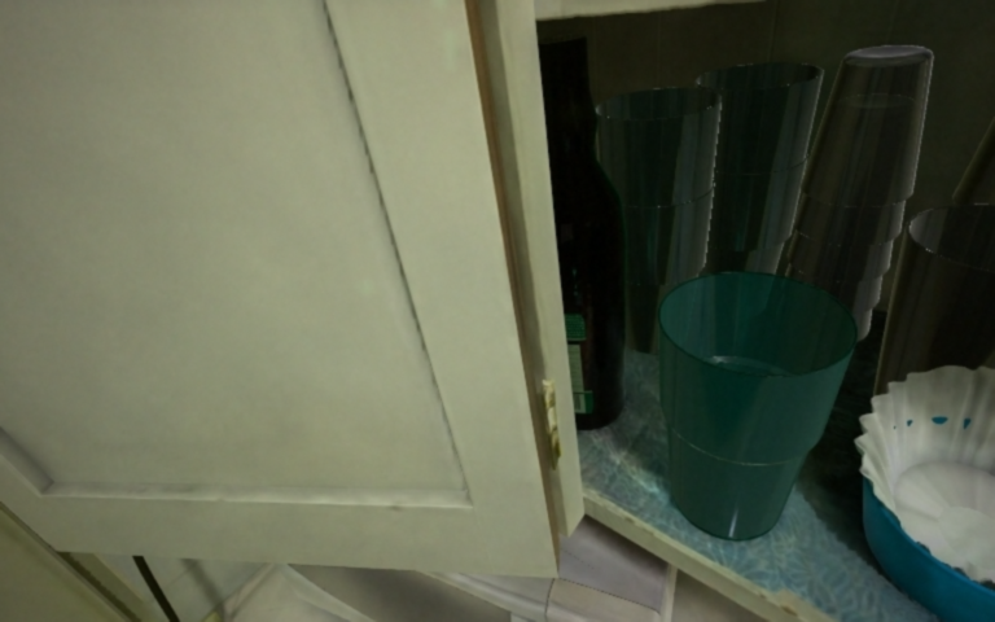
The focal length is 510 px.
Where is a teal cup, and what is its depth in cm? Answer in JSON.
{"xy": [744, 450], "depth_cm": 24.7}
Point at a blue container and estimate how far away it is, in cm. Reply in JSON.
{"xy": [965, 598], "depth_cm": 23.2}
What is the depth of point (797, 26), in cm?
39.1
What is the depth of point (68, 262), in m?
0.24
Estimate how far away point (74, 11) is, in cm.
17.8
